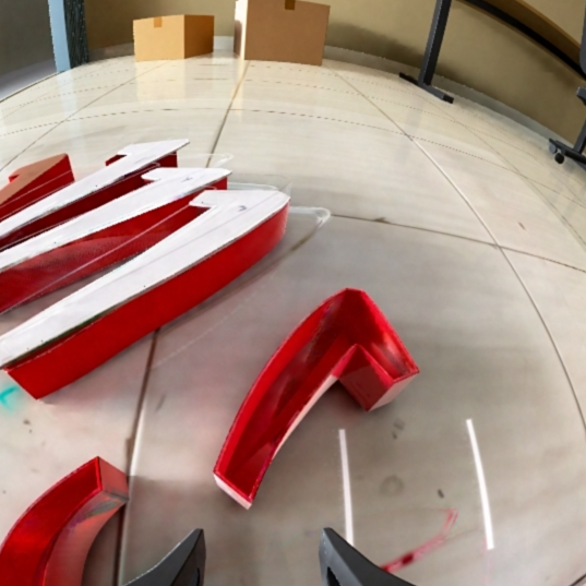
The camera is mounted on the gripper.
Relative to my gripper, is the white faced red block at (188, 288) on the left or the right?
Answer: Left
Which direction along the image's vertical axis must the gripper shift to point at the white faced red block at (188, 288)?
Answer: Up
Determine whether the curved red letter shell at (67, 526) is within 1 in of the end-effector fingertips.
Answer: No
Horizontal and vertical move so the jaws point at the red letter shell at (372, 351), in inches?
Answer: Right: 3.0 in; up: 1.7 in
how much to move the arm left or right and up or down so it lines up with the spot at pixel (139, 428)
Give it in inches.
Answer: Left: 2.9 in; up: 0.2 in
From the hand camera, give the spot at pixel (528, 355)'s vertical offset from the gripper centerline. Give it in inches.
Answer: Up: 1.1 in
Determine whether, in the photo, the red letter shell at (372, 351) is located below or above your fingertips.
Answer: Above
